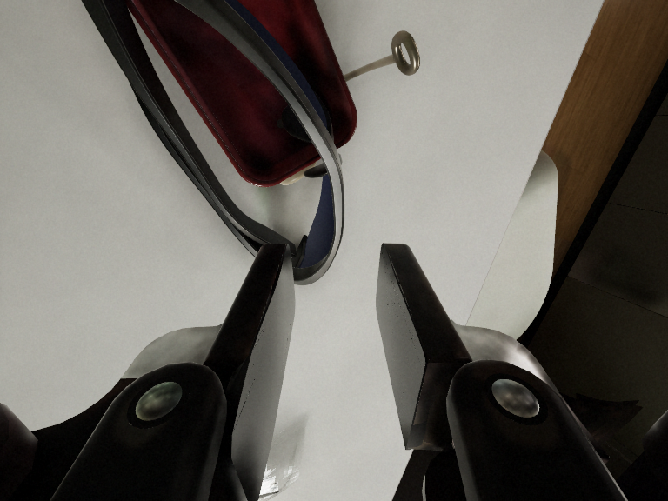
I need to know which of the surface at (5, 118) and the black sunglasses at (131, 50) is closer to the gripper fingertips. black sunglasses at (131, 50)
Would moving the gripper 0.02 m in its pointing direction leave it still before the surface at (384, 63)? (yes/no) yes
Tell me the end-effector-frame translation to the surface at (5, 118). 0.121 m to the left, 0.035 m up and 0.050 m forward
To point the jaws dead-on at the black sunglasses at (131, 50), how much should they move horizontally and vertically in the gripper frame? 0.055 m to the left and 0.053 m up
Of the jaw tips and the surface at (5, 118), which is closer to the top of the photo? the surface at (5, 118)
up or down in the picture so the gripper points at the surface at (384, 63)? up
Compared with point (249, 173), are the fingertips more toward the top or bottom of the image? bottom
